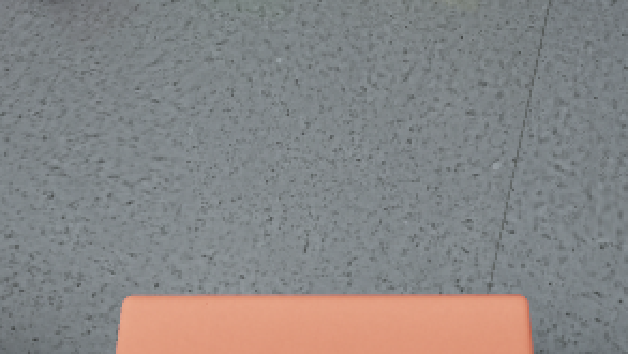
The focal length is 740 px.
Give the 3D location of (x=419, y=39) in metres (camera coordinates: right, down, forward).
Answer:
(0.063, -0.081, 0.429)

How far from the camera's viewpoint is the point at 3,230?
396 mm

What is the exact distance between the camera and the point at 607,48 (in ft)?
1.373

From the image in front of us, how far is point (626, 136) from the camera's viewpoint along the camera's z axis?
39.4 centimetres

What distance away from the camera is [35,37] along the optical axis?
0.447m

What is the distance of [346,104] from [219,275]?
118 millimetres

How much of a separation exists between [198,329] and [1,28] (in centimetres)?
40.7

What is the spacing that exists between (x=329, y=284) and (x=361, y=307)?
0.905 feet

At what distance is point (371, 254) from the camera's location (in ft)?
1.234

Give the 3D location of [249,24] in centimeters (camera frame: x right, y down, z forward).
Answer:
(-3.7, -9.1, 44.1)

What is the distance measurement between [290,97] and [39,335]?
17.8 cm

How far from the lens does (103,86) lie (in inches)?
16.91

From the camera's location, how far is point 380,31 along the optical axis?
1.423ft

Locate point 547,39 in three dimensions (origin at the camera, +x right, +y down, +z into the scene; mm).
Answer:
(138, -81, 424)

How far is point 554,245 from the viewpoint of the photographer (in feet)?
1.218

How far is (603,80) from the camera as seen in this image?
410 millimetres
